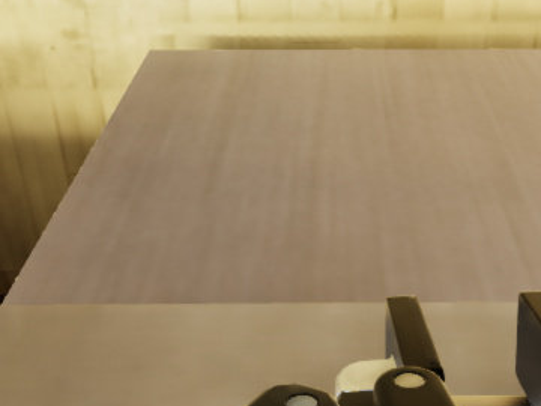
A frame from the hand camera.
Prompt: Where along the depth axis is point (374,193), counting from the camera? Give it in m. Leave out the unit.
Response: 0.539

Prompt: Quick sanity check: point (116,202) more than 0.7 m out from the camera? Return a boolean.
Response: False

Prompt: How do point (11,62) and point (164,328) compare, which is closer to the camera?
Response: point (164,328)

Prompt: Which one is closer up, point (214,272) or point (332,349)?
Response: point (332,349)

Prompt: How far is point (475,173) located from point (332,349)? Give it in m. Leave out the unit.
Response: 0.360

Prompt: I'd like the distance from the camera to point (475,173). Give it in m. Leave out the unit.
Response: 0.557

